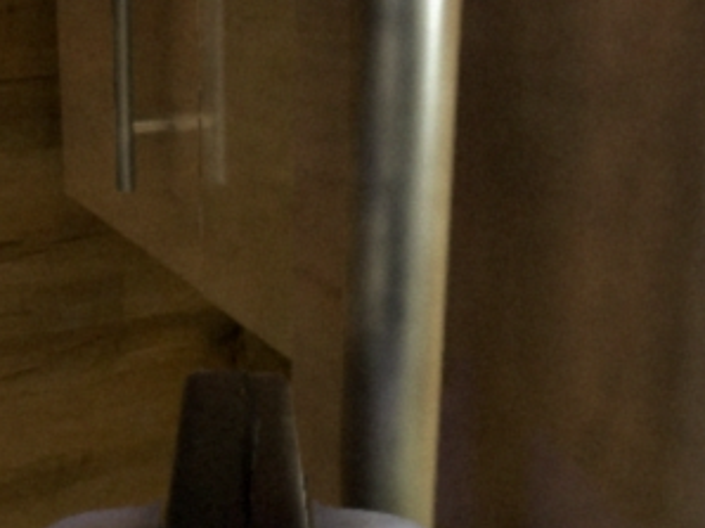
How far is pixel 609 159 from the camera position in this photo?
0.108 m

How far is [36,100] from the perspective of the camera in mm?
797

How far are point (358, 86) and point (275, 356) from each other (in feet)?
2.984

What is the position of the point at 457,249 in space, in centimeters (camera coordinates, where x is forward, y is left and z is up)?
(13.4, -1.4, 0.2)

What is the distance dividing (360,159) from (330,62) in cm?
6.9

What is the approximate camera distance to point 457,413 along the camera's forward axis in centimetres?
13.9

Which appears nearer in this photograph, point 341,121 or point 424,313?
point 424,313

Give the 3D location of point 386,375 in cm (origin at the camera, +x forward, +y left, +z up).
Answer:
(9.7, -0.3, -1.1)

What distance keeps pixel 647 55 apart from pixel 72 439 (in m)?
0.873

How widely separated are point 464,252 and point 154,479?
2.896ft

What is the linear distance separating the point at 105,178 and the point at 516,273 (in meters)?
0.553

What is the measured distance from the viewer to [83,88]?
659mm

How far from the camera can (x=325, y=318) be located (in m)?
0.170

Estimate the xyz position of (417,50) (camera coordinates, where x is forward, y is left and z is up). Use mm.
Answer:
(88, -6, 20)

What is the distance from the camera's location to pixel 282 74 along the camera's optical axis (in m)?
0.395

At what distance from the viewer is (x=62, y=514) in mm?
913

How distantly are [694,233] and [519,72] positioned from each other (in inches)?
1.21

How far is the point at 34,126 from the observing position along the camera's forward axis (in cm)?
80.2

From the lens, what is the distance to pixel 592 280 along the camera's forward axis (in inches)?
4.45
